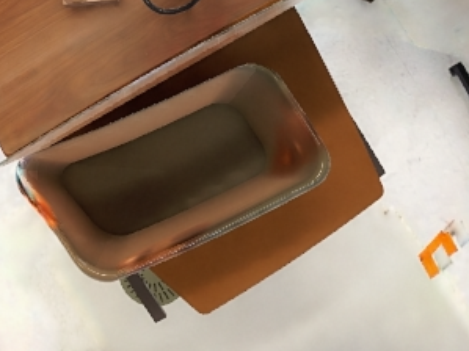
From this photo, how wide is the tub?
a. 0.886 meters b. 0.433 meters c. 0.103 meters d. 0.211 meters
d.
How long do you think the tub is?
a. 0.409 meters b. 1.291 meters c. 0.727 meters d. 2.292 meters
a.
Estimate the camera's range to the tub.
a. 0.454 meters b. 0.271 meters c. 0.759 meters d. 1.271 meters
c.
